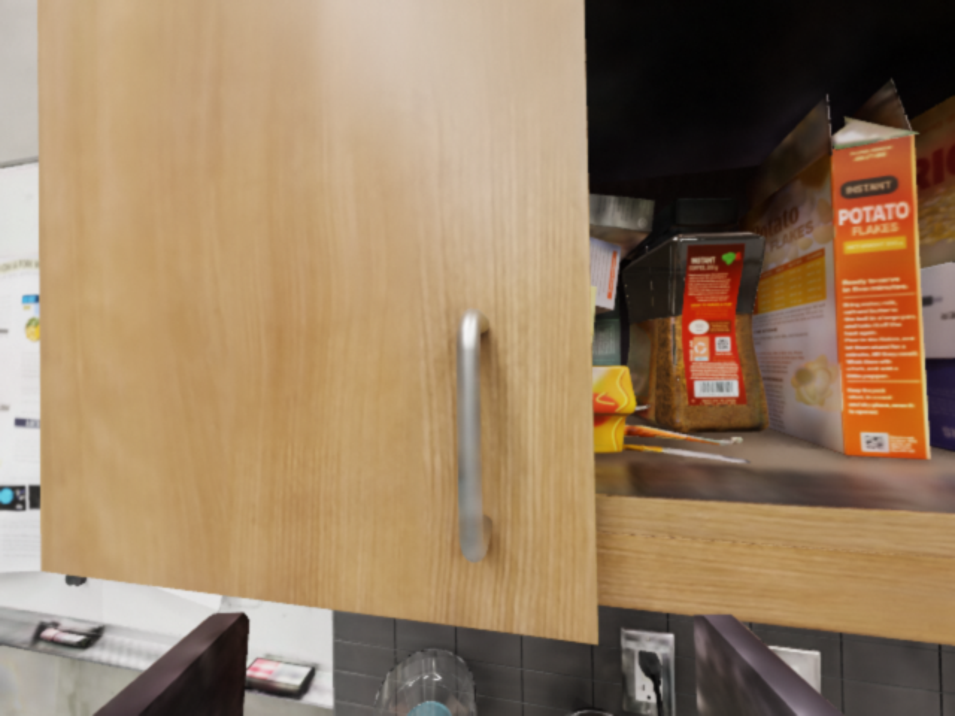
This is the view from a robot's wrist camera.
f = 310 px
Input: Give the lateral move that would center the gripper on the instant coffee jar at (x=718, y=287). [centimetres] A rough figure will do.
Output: Around 23 centimetres right.
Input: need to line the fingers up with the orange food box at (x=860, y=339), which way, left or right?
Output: I'd say right.
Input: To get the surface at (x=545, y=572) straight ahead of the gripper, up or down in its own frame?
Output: Go down.
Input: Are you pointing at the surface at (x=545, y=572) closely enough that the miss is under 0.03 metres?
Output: No.
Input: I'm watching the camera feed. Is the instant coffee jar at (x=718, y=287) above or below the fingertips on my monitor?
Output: The instant coffee jar at (x=718, y=287) appears above the fingertips in the image.
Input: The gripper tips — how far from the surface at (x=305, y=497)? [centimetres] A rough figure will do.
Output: Around 13 centimetres to the surface at (x=305, y=497).
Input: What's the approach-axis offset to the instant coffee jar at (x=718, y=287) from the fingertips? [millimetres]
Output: Looks like 207 millimetres.
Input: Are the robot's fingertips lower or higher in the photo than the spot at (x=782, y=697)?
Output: In the photo, the robot's fingertips appear higher than the spot at (x=782, y=697).
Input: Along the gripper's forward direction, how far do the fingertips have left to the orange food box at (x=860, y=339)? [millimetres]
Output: Around 135 millimetres to go.
